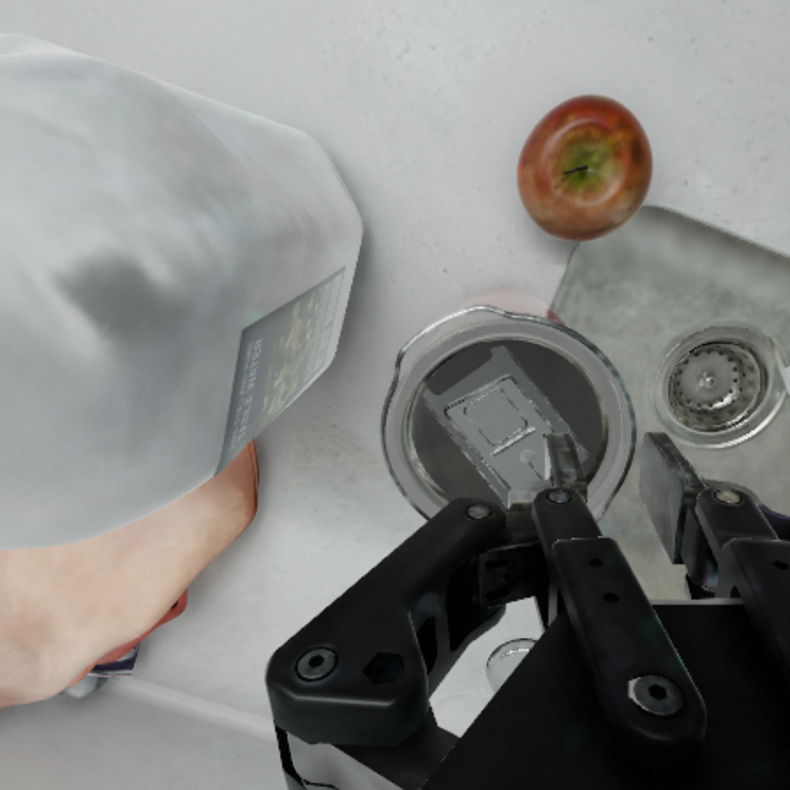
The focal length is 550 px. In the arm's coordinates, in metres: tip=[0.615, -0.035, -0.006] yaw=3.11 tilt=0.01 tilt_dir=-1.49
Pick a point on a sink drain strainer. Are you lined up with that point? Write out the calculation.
Sink drain strainer: at (711, 369)
Spot straight below the gripper: (587, 420)
Offset right in the picture ≈ 0.165 m
Offset up in the picture ≈ -0.075 m, ignoring height (the point only appears above the landing spot because of the viewpoint)
Picture right, in the arm's axes = (cos(yaw), sin(yaw)) = (cos(3.11), sin(3.11)) = (-1.000, 0.032)
Picture up, in the arm's axes = (-sin(yaw), cos(yaw)) = (-0.032, -1.000)
Move = offset right × picture right + offset up × picture up = 0.165 × (-1.000, 0.032) + (-0.075) × (-0.032, -1.000) = (-0.163, 0.080) m
Target = tip + move = (0.615, -0.035) + (-0.163, 0.080) = (0.452, 0.045) m
Distance to move = √((-0.163)² + 0.080²) = 0.182 m
Lined up (within 0.02 m)? 0.182 ≥ 0.02, so no
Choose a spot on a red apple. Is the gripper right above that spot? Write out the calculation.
Red apple: at (586, 134)
Spot straight below the gripper: (587, 420)
Offset right in the picture ≈ 0.007 m
Offset up in the picture ≈ 0.102 m
Picture right, in the arm's axes = (cos(yaw), sin(yaw)) = (cos(3.11), sin(3.11)) = (-1.000, 0.032)
Picture up, in the arm's axes = (-sin(yaw), cos(yaw)) = (-0.032, -1.000)
Move = offset right × picture right + offset up × picture up = 0.007 × (-1.000, 0.032) + 0.102 × (-0.032, -1.000) = (-0.010, -0.102) m
Target = tip + move = (0.615, -0.035) + (-0.010, -0.102) = (0.605, -0.137) m
Distance to move = √((-0.010)² + (-0.102)²) = 0.102 m
Lined up (within 0.02 m)? 0.102 ≥ 0.02, so no
